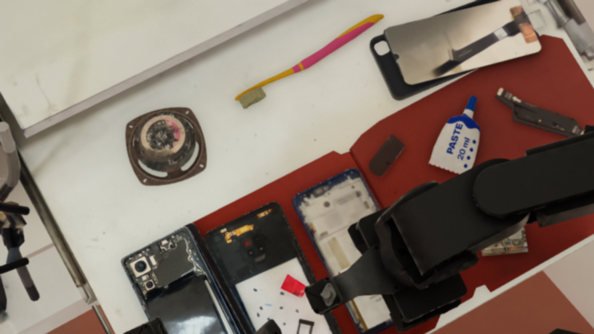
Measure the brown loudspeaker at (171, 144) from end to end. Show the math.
Actual size ≈ 7.9 cm
Edge pixels: (128, 155), (204, 136)
Size in the image = √((204 - 128)² + (155 - 136)²) = 78 px
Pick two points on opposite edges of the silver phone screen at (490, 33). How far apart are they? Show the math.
Actual size ≈ 16.6 cm
Edge pixels: (393, 58), (545, 20)
Size in the image = √((545 - 393)² + (58 - 20)²) = 157 px
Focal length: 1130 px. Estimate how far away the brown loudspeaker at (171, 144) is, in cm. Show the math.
Depth = focal length × actual size / size in the image = 1130 × 7.9 / 78 = 114.4 cm
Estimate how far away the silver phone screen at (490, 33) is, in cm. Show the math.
Depth = focal length × actual size / size in the image = 1130 × 16.6 / 157 = 119.5 cm
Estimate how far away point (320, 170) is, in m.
1.158
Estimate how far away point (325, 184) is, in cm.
115.0
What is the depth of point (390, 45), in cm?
117.9
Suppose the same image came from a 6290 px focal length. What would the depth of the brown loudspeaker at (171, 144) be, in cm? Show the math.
Depth = focal length × actual size / size in the image = 6290 × 7.9 / 78 = 637.1 cm
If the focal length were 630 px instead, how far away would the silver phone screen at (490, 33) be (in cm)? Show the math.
Depth = focal length × actual size / size in the image = 630 × 16.6 / 157 = 66.6 cm
